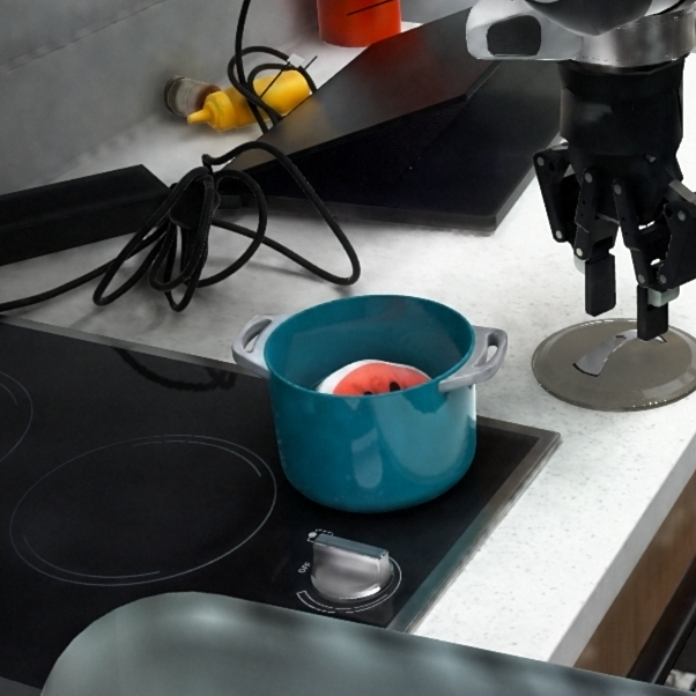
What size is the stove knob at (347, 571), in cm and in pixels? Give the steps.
Actual span ≈ 4.1 cm
Opposite edges: (313, 563), (390, 583)
Apparent span = √((390 - 313)² + (583 - 563)²) = 80 px
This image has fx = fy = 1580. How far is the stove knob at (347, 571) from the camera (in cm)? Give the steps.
Depth = focal length × actual span / apparent span = 1580 × 4.1 / 80 = 81.0 cm
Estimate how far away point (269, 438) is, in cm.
92.1
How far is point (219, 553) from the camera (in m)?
0.822
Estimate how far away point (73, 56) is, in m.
1.300
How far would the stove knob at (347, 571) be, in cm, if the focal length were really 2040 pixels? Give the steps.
Depth = focal length × actual span / apparent span = 2040 × 4.1 / 80 = 104.5 cm
